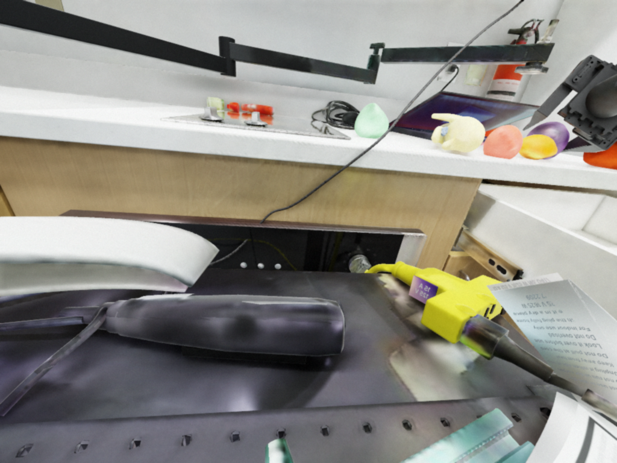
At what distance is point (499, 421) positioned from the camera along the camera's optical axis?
0.425 ft

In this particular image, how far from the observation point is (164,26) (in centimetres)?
75.3

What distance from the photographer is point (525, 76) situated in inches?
35.48

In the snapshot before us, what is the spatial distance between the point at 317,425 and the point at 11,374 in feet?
0.676

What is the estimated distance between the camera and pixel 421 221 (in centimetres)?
44.9

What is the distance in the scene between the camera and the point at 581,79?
0.404 metres

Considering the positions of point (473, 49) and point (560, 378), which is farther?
point (473, 49)

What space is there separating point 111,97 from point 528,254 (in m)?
1.191

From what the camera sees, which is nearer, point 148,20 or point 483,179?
point 148,20

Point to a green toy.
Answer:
(374, 123)

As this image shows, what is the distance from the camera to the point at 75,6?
71.6 cm

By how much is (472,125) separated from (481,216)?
0.174 meters

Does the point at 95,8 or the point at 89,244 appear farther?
the point at 95,8

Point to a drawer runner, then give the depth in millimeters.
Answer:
(502,269), 398 millimeters

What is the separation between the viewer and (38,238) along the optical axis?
0.289ft

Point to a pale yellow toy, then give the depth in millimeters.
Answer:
[470, 137], 372 millimeters

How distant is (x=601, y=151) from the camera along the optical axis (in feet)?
1.404

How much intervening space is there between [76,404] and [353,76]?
0.676m

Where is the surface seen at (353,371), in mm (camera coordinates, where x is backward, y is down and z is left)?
(-188, 109, -35)

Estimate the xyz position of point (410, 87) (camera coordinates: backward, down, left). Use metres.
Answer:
(-0.888, -0.527, -0.375)
